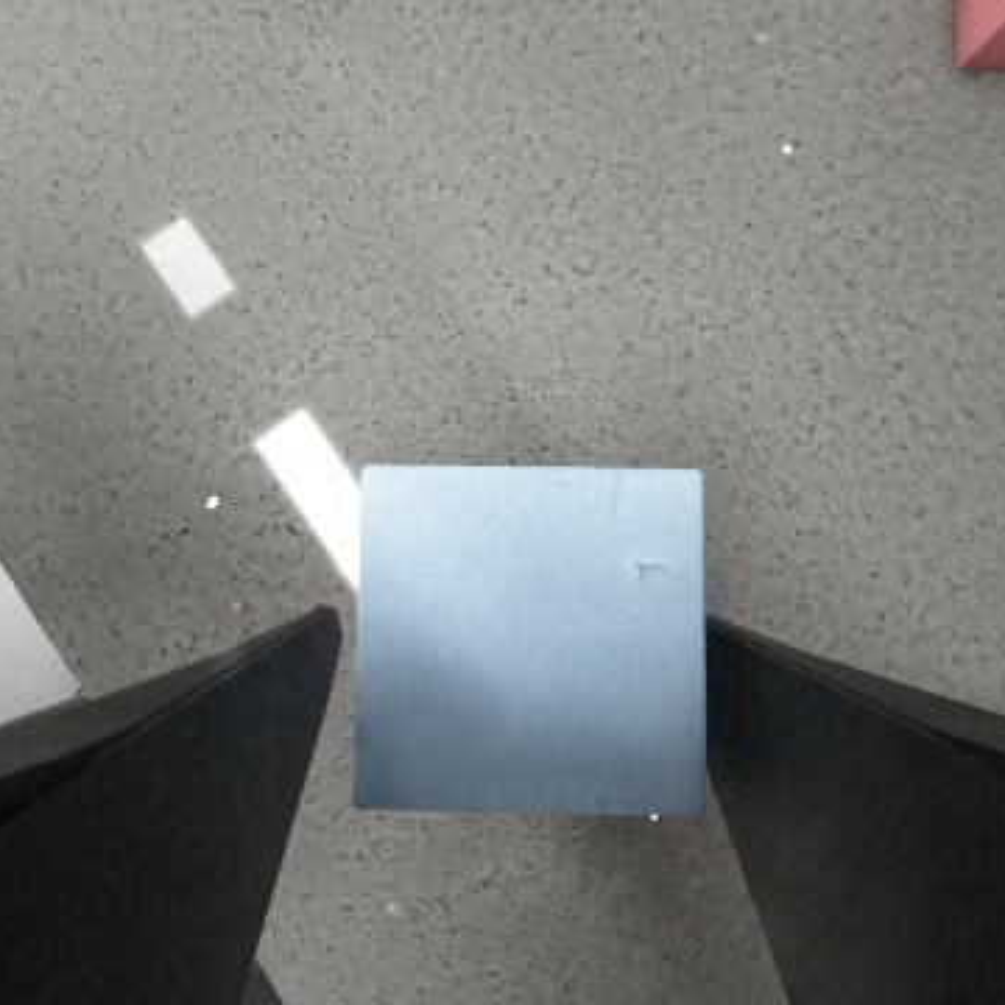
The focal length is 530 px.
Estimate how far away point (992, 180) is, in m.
0.205
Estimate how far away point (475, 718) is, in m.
0.084
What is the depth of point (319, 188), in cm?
20.7
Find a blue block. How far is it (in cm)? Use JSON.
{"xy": [475, 640], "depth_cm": 8.5}
